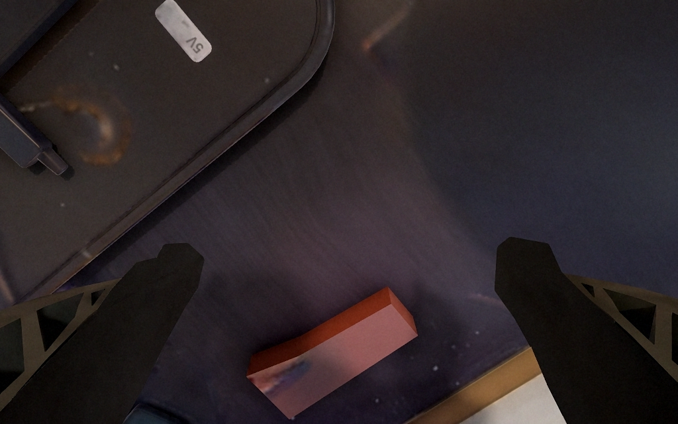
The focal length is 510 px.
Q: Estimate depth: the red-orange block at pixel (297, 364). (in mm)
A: 209 millimetres
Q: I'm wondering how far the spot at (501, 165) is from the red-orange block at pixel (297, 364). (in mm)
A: 115 millimetres
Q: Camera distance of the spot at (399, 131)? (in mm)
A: 193 millimetres
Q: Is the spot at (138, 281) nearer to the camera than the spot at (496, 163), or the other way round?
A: The spot at (138, 281)
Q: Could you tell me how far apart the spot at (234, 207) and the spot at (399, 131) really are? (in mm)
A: 72 millimetres
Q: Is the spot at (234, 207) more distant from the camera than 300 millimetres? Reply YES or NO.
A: NO
